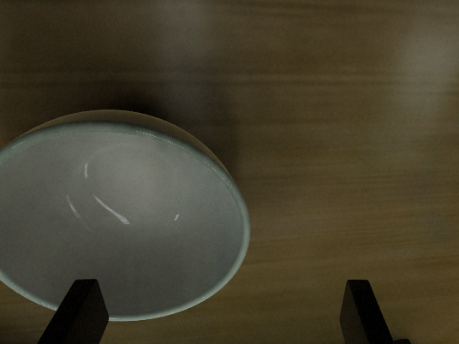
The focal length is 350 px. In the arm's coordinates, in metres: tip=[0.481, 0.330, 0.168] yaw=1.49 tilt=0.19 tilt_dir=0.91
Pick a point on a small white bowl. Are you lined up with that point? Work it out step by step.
Small white bowl: at (43, 200)
Spot straight below the gripper: (212, 167)
Error right in the image: about -0.096 m
Error up in the image: about -0.016 m
Image right, in the arm's axes = (cos(yaw), sin(yaw)) = (cos(1.49), sin(1.49)) = (0.081, 0.997)
Image up, in the arm's axes = (-sin(yaw), cos(yaw)) = (-0.997, 0.081)
Move = error right * image right + error up * image up = -0.096 * (0.081, 0.997) + (-0.016) * (-0.997, 0.081) = (0.008, -0.097) m
Goal = tip + move = (0.481, 0.330) + (0.008, -0.097) = (0.489, 0.233) m
Length of the move = sqrt(0.008^2 + (-0.097)^2) = 0.097 m
Lined up (within 0.02 m)? 0.097 >= 0.02, so no
